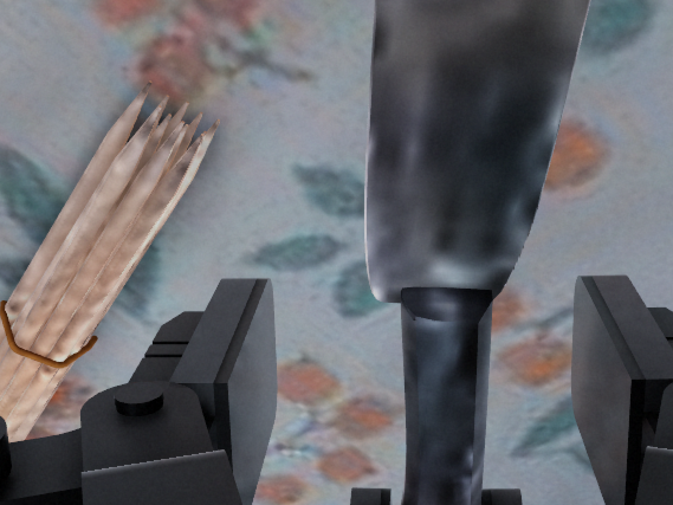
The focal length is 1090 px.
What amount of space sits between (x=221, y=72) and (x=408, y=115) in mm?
148

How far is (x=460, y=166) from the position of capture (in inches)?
5.12

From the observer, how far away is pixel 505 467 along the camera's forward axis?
0.368m

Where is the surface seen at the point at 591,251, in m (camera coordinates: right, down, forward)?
(0.071, 0.000, 0.299)

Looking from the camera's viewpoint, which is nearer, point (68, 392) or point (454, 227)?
point (454, 227)

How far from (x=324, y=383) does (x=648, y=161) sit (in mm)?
125

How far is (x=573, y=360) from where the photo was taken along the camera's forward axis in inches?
6.25

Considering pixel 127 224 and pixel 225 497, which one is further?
pixel 127 224

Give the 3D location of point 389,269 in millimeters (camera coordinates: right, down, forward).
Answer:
(7, 2, 144)

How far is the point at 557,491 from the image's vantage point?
0.376 m

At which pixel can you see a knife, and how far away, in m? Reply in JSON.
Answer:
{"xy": [481, 122], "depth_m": 0.125}

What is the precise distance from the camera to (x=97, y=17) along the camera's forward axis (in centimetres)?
25.7

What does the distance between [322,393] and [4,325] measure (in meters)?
0.097

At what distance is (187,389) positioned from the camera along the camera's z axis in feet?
0.391

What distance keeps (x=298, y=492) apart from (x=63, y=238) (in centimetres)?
13.4

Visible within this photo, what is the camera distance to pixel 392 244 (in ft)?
0.460

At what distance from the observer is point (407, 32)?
117 mm

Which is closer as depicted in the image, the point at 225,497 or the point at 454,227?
the point at 225,497
